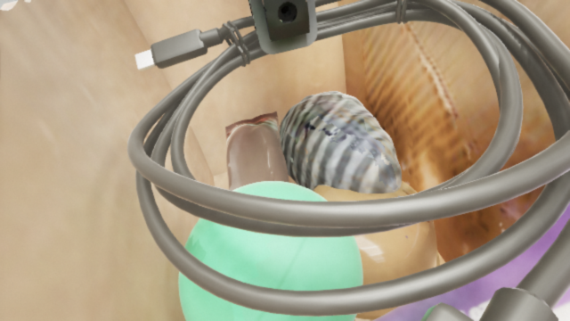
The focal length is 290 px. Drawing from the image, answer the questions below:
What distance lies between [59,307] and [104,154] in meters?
0.048

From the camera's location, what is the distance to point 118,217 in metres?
0.085

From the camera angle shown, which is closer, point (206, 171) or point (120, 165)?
point (120, 165)

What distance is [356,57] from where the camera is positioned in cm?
19.5

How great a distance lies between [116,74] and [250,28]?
0.092 meters

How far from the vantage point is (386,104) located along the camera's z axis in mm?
178

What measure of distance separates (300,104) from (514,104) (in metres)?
0.132

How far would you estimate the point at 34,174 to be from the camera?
60 mm

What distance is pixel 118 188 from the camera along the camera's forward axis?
0.090 metres

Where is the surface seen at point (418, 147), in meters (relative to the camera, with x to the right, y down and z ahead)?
(0.071, -0.007, 0.156)

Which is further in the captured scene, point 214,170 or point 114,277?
point 214,170

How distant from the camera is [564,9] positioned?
0.076 m

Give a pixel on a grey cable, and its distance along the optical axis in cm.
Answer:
(550, 81), 6.4 cm

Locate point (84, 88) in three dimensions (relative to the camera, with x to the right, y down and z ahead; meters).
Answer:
(-0.064, -0.023, 0.093)

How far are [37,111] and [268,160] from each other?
0.344ft

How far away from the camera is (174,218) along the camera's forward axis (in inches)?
4.95

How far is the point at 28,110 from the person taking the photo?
6.5 cm

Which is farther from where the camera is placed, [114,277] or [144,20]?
[144,20]
